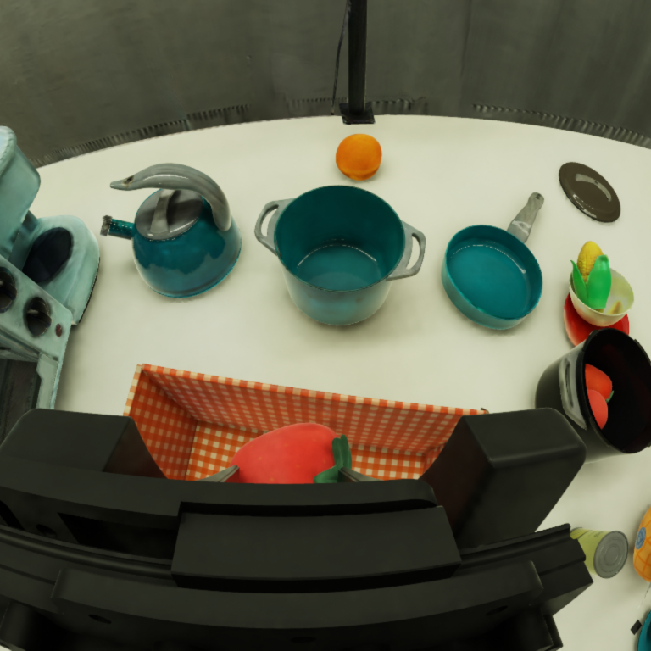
Q: What is the depth value of the kitchenware at x=153, y=223?
A: 0.346 m or so.
Q: Robot self-check: advance 0.6 m in gripper direction; still short of the teal kettle at x=216, y=245? Return a boolean.
A: False
Q: how far to the teal frying pan at x=475, y=281 from the fingertips
A: It's 0.320 m.
Q: Please state the horizontal and vertical adjustment that aligns the gripper's axis with the kitchenware at x=153, y=223.
A: Shift 0.126 m left and 0.050 m up.
